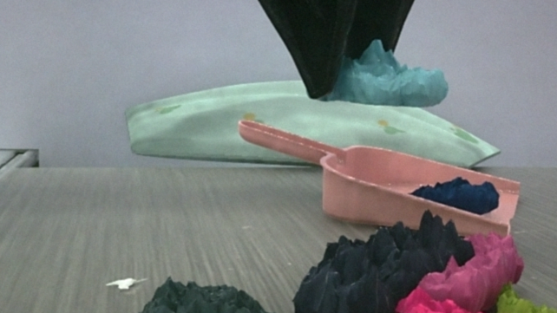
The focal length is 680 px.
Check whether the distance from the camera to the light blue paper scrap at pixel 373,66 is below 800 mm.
yes
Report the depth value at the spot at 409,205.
roughly 403 mm
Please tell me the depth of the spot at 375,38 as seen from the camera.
roughly 373 mm
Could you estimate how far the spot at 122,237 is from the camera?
roughly 378 mm
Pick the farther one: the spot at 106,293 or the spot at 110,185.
the spot at 110,185
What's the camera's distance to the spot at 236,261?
roughly 339 mm
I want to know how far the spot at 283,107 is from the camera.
roughly 647 mm
